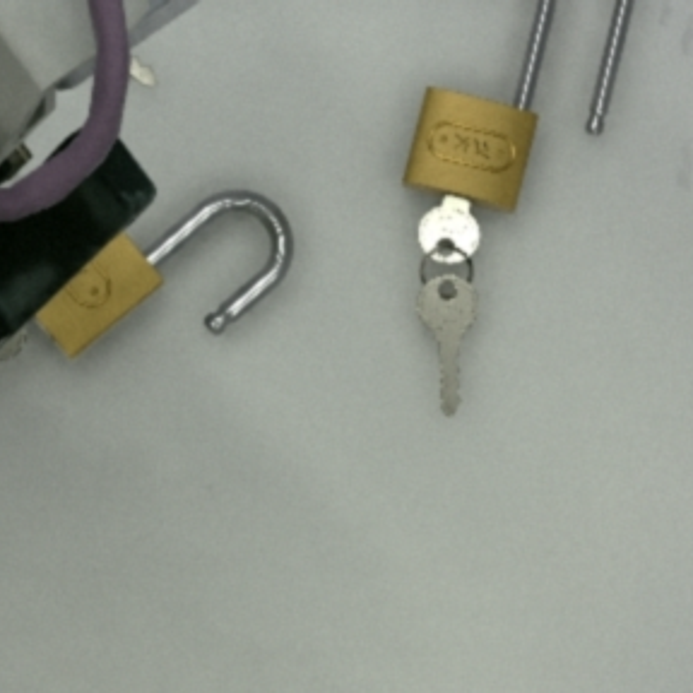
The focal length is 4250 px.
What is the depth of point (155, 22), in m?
0.828
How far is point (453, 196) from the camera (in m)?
1.083
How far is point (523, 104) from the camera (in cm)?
108.6
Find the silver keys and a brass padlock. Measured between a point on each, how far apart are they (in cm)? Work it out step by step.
Silver keys: pixel (460, 224), depth: about 108.4 cm
Brass padlock: pixel (70, 328), depth: about 107.4 cm
Difference in the image plane: about 10.2 cm
Depth difference = 108.4 - 107.4 = 1.0 cm
Straight-line distance = sqrt(difference in the image plane^2 + depth difference^2) = sqrt(10.2^2 + 1.0^2) = 10.2 cm
